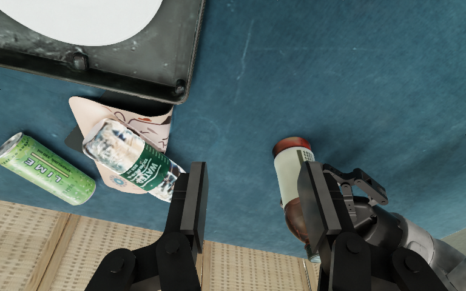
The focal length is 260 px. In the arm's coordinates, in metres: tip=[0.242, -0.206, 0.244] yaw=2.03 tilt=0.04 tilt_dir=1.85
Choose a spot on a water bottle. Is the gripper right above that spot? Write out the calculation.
Water bottle: at (110, 150)
Going straight down, the gripper lands at: (235, 13)
Offset right in the image ~ -0.174 m
Offset up in the image ~ -0.153 m
Image right, in the arm's axes = (cos(yaw), sin(yaw)) = (cos(2.03), sin(2.03)) = (-0.443, 0.896)
Image up, in the arm's axes = (-sin(yaw), cos(yaw)) = (-0.896, -0.443)
Move = offset right * image right + offset up * image up = -0.174 * (-0.443, 0.896) + (-0.153) * (-0.896, -0.443) = (0.214, -0.088) m
Target = tip + move = (0.242, -0.206) + (0.214, -0.088) = (0.456, -0.294) m
Distance to move = sqrt(0.214**2 + (-0.088)**2) = 0.231 m
Lined up (within 0.02 m)? 0.231 >= 0.02, so no
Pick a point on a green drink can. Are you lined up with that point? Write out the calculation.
Green drink can: at (48, 170)
Going straight down, the gripper lands at: (235, 13)
Offset right in the image ~ -0.298 m
Offset up in the image ~ -0.214 m
Image right, in the arm's axes = (cos(yaw), sin(yaw)) = (cos(2.03), sin(2.03)) = (-0.443, 0.896)
Image up, in the arm's axes = (-sin(yaw), cos(yaw)) = (-0.896, -0.443)
Move = offset right * image right + offset up * image up = -0.298 * (-0.443, 0.896) + (-0.214) * (-0.896, -0.443) = (0.324, -0.172) m
Target = tip + move = (0.242, -0.206) + (0.324, -0.172) = (0.566, -0.378) m
Distance to move = sqrt(0.324**2 + (-0.172)**2) = 0.367 m
Lined up (within 0.02 m)? 0.367 >= 0.02, so no
